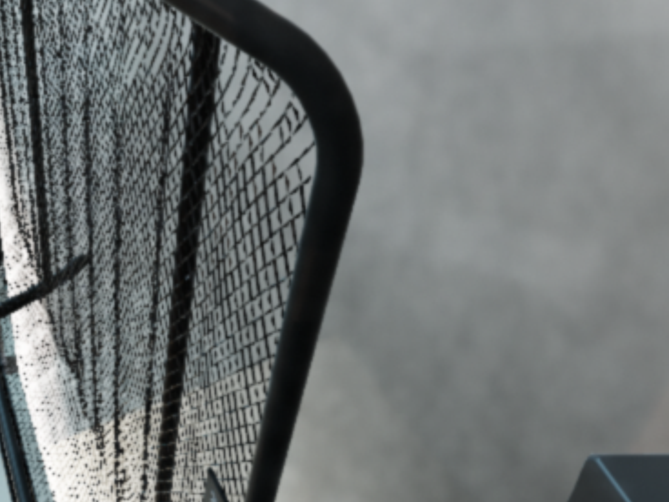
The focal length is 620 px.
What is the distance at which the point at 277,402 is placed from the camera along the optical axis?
99 millimetres

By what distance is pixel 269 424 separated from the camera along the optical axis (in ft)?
0.34

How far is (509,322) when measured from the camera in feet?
0.39

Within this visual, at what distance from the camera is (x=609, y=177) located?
0.10m

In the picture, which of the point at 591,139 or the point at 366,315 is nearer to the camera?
the point at 591,139

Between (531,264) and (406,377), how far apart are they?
0.05 metres

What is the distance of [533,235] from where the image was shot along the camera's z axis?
0.11 metres

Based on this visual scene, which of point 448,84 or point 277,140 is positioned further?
point 277,140

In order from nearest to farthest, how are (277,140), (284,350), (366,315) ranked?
(284,350) < (366,315) < (277,140)

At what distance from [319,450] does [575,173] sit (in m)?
0.12

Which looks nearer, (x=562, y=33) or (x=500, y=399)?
(x=562, y=33)

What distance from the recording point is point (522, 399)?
12.1 cm

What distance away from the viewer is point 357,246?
0.16 meters

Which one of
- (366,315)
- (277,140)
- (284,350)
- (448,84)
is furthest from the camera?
(277,140)

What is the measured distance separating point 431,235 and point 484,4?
4.7 cm

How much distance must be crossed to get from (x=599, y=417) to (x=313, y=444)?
106 mm

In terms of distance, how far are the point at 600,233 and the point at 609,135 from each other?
1.5cm

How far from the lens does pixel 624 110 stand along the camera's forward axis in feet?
0.31

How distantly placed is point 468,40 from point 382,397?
0.09m

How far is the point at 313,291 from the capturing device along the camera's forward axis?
85 millimetres

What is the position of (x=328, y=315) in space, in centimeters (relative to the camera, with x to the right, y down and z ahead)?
(-0.2, 1.8, 17.4)

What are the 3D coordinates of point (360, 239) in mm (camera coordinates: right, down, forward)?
(6, -3, 154)

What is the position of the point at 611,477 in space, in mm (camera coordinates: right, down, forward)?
(21, 18, 51)
